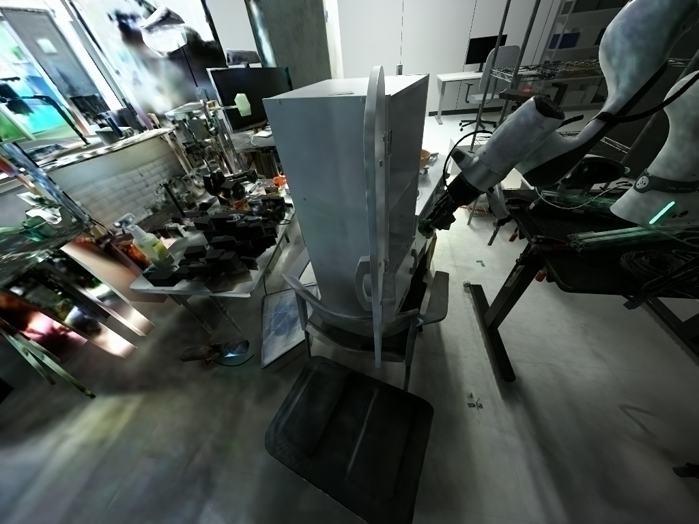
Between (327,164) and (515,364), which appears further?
(515,364)

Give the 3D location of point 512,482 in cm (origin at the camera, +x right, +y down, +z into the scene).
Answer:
(64.8, 87.3, 92.5)

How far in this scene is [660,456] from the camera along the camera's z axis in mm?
942

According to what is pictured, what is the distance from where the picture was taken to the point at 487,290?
161.2 cm

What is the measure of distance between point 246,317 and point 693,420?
7.586 ft

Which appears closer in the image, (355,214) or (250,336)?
(355,214)

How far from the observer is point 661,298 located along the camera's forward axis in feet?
4.757

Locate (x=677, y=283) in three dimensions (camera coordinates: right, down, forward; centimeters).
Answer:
(80.5, 5.3, 57.3)

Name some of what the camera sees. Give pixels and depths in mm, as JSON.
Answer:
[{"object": "chair", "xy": [360, 344], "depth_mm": 922}, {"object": "black storage box", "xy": [375, 454], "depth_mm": 807}, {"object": "bottle", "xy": [146, 244], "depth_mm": 1051}]

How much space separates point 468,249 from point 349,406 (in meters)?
1.563

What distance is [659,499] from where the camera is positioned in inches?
33.81

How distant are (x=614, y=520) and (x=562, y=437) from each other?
0.789 ft

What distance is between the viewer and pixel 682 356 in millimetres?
1201

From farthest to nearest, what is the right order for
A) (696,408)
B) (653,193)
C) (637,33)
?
(696,408)
(653,193)
(637,33)

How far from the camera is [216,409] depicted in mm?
1215

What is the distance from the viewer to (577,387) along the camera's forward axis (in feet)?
3.742

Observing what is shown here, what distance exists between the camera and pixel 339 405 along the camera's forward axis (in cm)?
92.1

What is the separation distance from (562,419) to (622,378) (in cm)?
42.3
